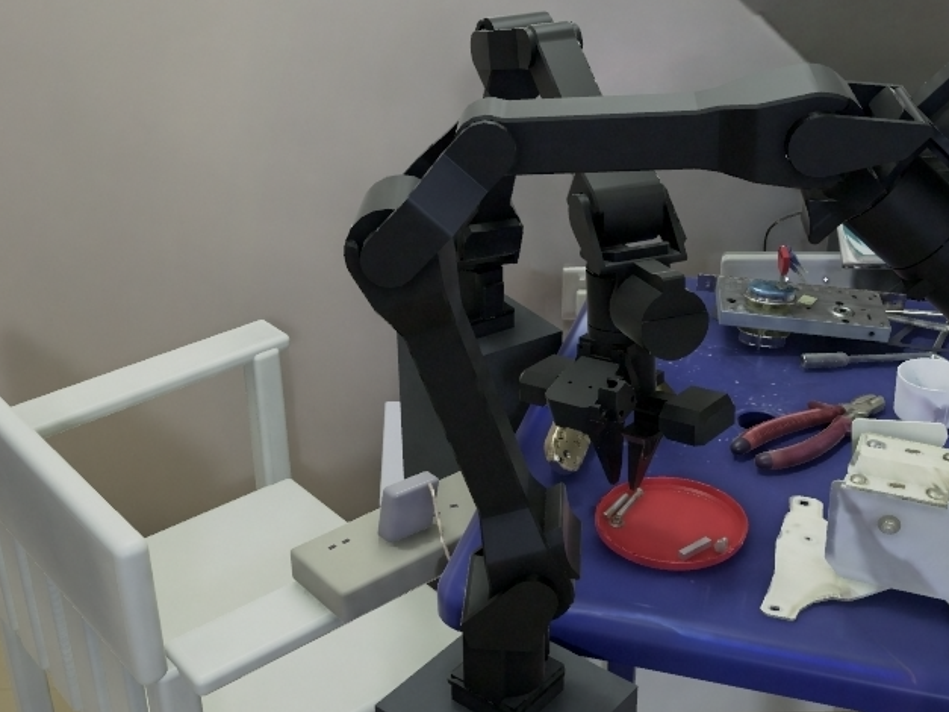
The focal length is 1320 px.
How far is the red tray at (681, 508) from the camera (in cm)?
113.9
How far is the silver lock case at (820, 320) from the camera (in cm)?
136.5
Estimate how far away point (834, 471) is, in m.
1.23
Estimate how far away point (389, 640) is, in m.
1.48
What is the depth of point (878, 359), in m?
1.40
